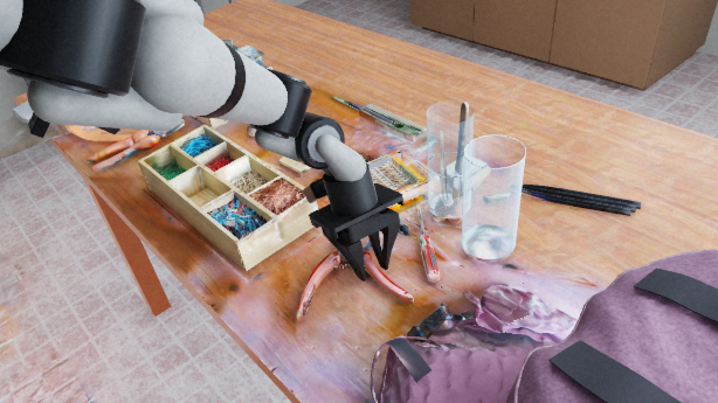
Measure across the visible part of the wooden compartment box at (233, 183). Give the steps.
Real span ≈ 14.8 cm
Edges: (195, 228), (257, 157)
Apparent span = √((257 − 195)² + (228 − 157)²) = 94 px
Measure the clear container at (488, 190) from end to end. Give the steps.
Real span ≈ 15.9 cm
Edges: (489, 261), (496, 134)
Apparent span = √((496 − 489)² + (261 − 134)²) = 127 px
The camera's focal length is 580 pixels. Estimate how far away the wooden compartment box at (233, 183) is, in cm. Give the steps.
Distance from the camera = focal length × real span / apparent span = 580 × 14.8 / 94 = 91.3 cm
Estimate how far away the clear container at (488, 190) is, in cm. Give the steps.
Distance from the camera = focal length × real span / apparent span = 580 × 15.9 / 127 = 72.6 cm
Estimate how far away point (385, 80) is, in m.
1.143
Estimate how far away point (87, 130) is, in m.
1.184
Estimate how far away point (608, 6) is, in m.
2.149
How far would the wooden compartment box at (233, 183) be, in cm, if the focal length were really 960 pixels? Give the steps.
Distance from the camera = focal length × real span / apparent span = 960 × 14.8 / 94 = 151.1 cm
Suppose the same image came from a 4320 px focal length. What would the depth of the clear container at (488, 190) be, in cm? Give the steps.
Distance from the camera = focal length × real span / apparent span = 4320 × 15.9 / 127 = 540.9 cm
